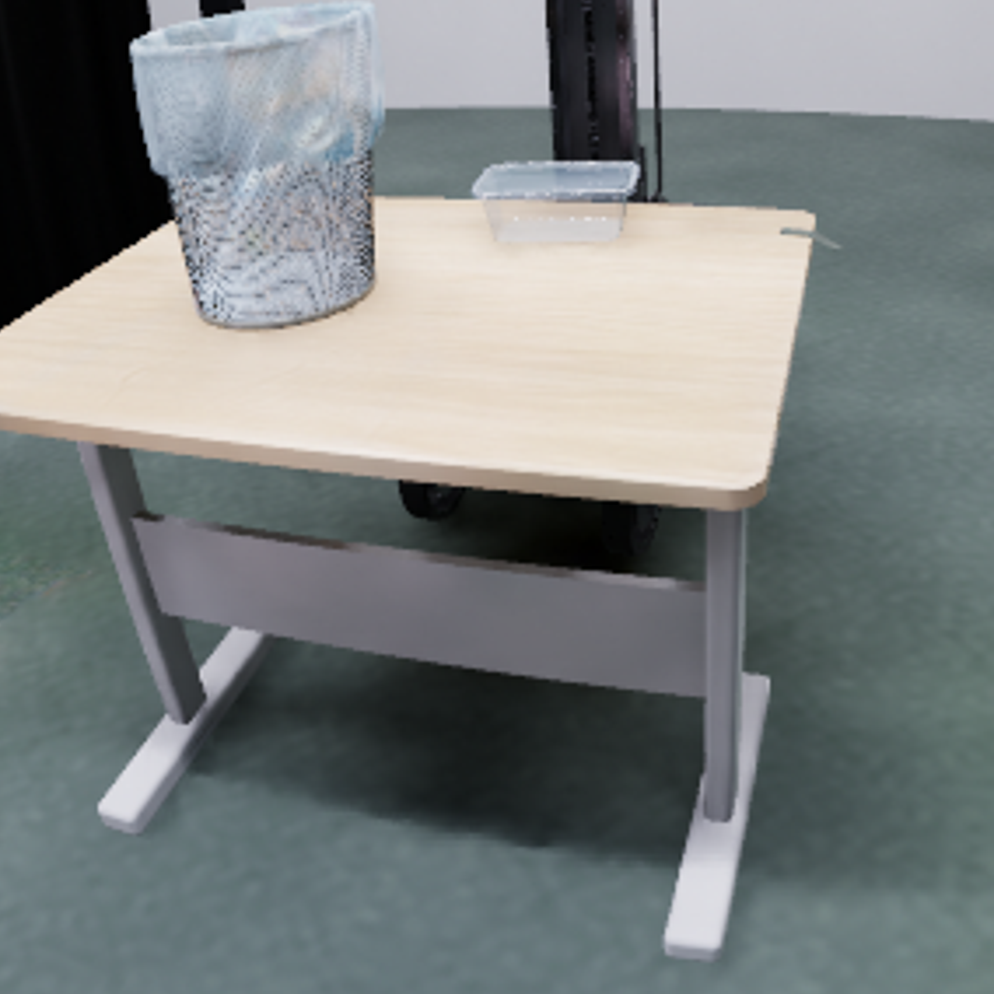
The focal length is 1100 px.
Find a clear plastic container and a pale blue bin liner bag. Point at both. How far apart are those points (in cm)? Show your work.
Clear plastic container: pixel (582, 222), depth ≈ 116.1 cm
Pale blue bin liner bag: pixel (215, 82), depth ≈ 87.0 cm
Gap in the image plane ≈ 31.3 cm
Depth gap = 116.1 - 87.0 = 29.1 cm
Distance = sqrt(gap in the image plane^2 + depth gap^2) = sqrt(31.3^2 + 29.1^2) = 42.7 cm
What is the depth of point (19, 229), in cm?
206.8
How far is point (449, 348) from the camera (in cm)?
94.7
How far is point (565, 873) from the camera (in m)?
1.136
